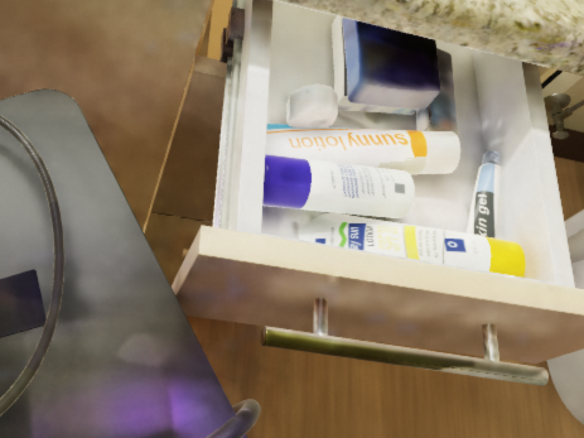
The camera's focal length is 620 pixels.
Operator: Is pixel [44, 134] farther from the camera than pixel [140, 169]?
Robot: nope
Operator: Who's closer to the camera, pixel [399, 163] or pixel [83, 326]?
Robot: pixel [83, 326]
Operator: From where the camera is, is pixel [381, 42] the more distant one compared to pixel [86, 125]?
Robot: yep
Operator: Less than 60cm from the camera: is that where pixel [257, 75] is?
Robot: yep
